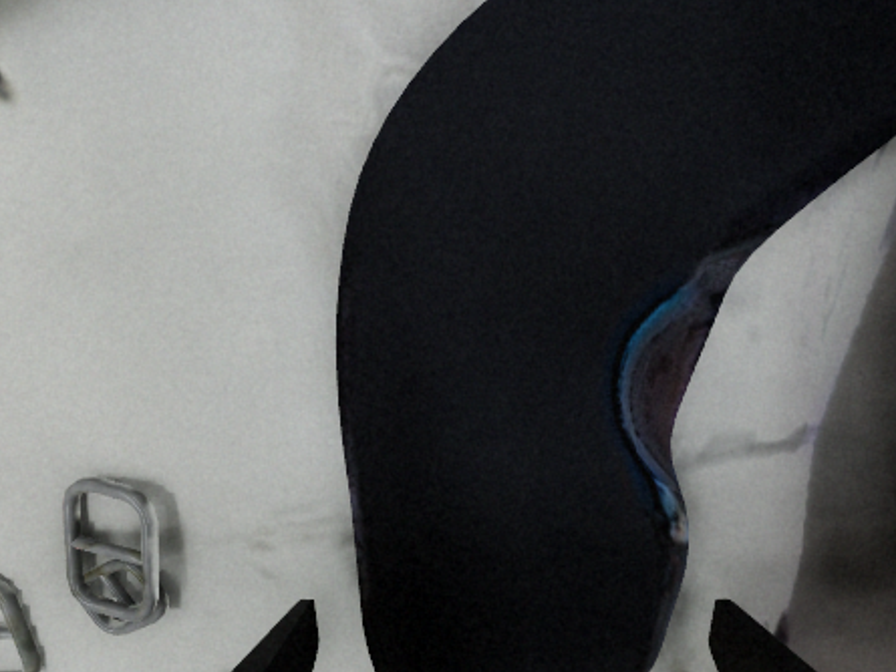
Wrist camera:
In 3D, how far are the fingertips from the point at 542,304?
0.072 m
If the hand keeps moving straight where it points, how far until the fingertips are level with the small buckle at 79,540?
0.009 m
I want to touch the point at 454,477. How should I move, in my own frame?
left: 0.014 m; up: 0.030 m; forward: 0.009 m
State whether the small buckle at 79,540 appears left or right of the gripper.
left
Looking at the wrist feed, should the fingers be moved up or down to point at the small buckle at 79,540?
up
